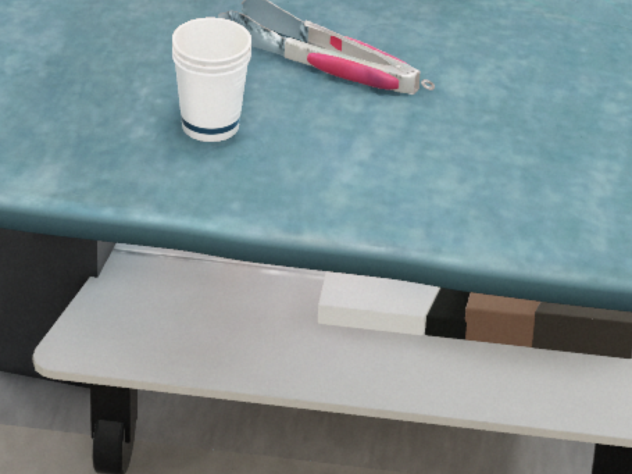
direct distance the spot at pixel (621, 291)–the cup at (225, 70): 0.41 meters
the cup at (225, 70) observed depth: 2.47 meters
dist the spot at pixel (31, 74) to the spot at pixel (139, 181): 0.20 meters
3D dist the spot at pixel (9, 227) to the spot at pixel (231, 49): 0.27 meters
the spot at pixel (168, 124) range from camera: 2.55 meters
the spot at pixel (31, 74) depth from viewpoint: 2.61 meters
